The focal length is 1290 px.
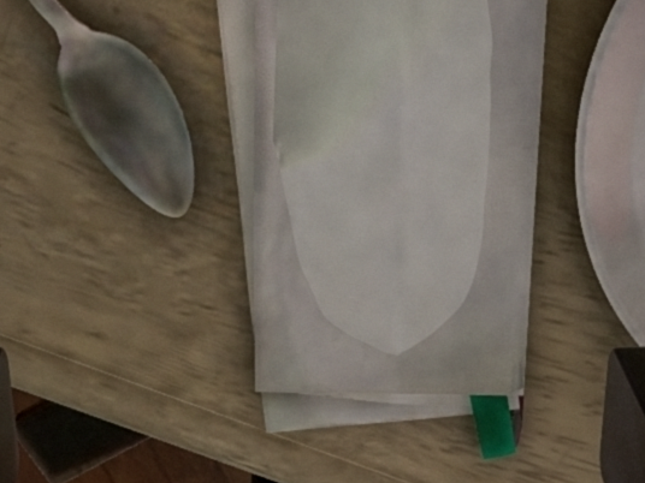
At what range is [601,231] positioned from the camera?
326 mm

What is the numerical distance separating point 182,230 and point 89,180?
0.03 m

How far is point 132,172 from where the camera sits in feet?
1.08

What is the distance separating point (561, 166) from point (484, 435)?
0.08m

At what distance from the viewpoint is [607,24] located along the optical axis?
306 millimetres

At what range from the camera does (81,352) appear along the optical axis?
0.35 metres

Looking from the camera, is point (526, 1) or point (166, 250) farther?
point (166, 250)

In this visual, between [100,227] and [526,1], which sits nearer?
[526,1]

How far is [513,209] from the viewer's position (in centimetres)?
33.8

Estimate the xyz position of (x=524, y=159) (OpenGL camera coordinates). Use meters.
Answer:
(0.052, 0.021, -0.333)

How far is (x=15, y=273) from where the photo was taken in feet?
1.13

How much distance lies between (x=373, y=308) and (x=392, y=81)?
0.06m

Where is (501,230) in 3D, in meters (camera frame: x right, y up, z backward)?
(0.047, 0.003, -0.340)

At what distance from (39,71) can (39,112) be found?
1.1 centimetres

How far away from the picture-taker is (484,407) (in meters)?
0.36

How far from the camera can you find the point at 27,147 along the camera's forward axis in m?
0.33
